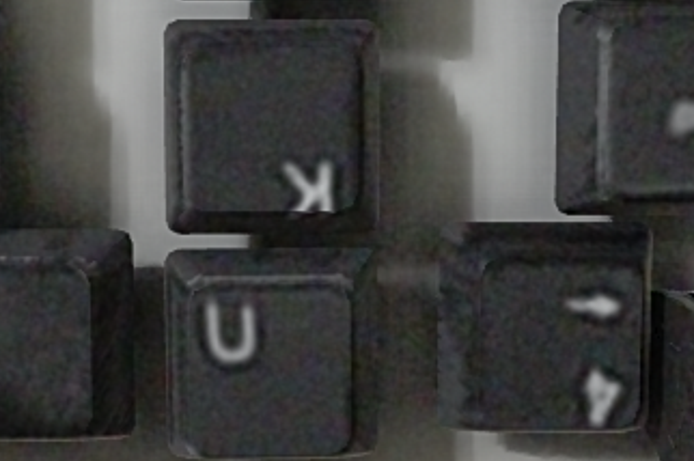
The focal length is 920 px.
Judging by the image, how wide do you think the black keycap located at (576, 326) is? Give it in centimetres.
-> 1.7 centimetres
